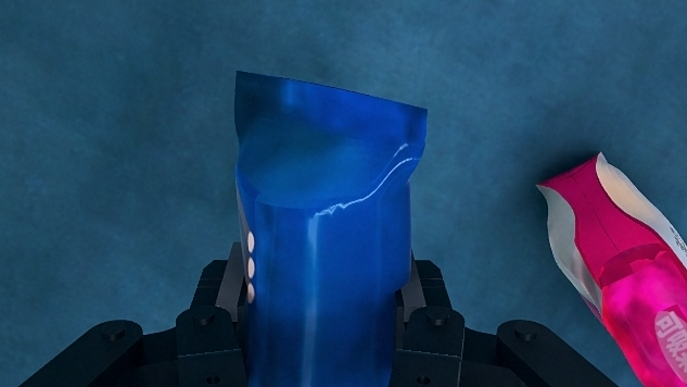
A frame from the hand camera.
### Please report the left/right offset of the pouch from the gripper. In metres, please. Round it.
0.10 m to the right

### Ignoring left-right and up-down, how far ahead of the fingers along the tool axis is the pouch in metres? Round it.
0.03 m

